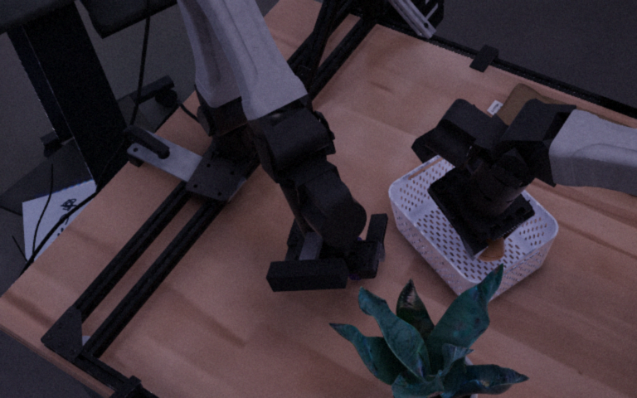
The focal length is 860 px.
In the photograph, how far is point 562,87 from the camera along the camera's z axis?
1340 mm

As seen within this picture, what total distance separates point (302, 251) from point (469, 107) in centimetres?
25.4

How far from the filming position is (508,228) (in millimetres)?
1037

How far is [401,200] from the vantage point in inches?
46.53

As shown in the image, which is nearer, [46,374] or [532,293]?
[532,293]

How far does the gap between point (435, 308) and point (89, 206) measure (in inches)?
20.91

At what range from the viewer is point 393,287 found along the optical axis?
3.780ft

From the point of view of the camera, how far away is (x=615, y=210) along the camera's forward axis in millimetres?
1193

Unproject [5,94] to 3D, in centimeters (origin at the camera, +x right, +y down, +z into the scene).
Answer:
(-95.2, -31.6, 261.4)

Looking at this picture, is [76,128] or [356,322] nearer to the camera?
[356,322]

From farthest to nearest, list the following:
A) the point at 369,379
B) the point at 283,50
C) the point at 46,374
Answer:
the point at 46,374 → the point at 283,50 → the point at 369,379

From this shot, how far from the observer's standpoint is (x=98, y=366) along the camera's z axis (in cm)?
110.5

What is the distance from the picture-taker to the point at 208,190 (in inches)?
48.63

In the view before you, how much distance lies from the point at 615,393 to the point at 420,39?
0.656 metres

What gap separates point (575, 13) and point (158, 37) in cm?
128.8

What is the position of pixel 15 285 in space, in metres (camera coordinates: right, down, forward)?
(-0.425, 0.122, 1.206)

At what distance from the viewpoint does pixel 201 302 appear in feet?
3.820
